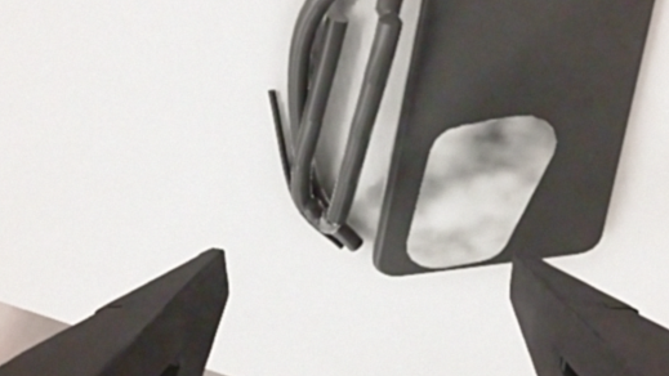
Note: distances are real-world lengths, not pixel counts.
- Judging from the image, how far is the spot at pixel <246, 74> from the spot at pixel <444, 269>?
- 90 mm.
- From the viewpoint of this shot, is the spot at pixel <334, 107> under 400 mm away? True or false?
- True.
- How much farther away does the spot at pixel <655, 316> sit than the spot at pixel <246, 74>?
- 54 mm.
- Which is nearer to the camera, would you say: the spot at pixel <444, 269> or the spot at pixel <10, 334>?
- The spot at pixel <444, 269>.
- How far is the spot at pixel <334, 107> located from the spot at pixel <655, 316>?
- 148 mm.
- Next: the spot at pixel <600, 139> or the spot at pixel <632, 269>, which is closer to the camera?
- The spot at pixel <600, 139>.
